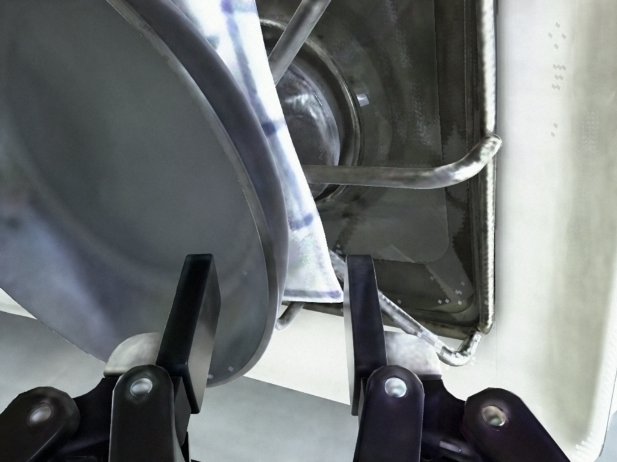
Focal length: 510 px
distance from camera to the stove grate at (476, 161) in centimeters? Answer: About 17.8 cm.
Which is the more distant of the spot at (122, 326) and the spot at (607, 233)? Answer: I'd go with the spot at (122, 326).
Is the spot at (399, 46) less than 10 cm out from the lens? Answer yes or no. Answer: No.
farther from camera: the spot at (287, 441) or the spot at (96, 253)? Answer: The spot at (287, 441) is farther.
Distance of the spot at (147, 43) relative to the stove grate at (476, 161) in centimeters? Answer: About 12.5 cm.
